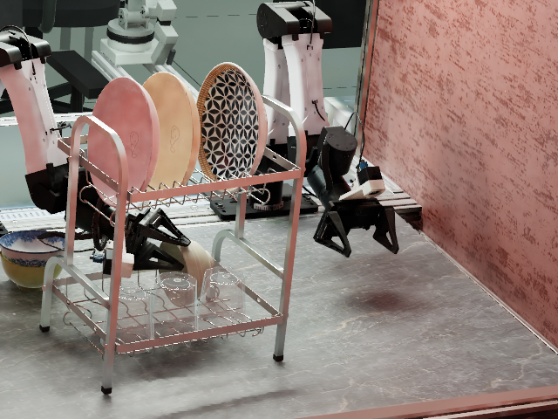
I want to know how far the silver dish rack at (276, 176) is from the camera. Answer: 3.06 m.
How much more distant from the viewpoint is point (273, 71) than point (148, 379)? Answer: 0.51 m.
How far is point (300, 308) from where the picture was taken? Answer: 3.41 m.
Which is more close to camera, point (279, 223) or point (77, 127)? Answer: Point (77, 127).
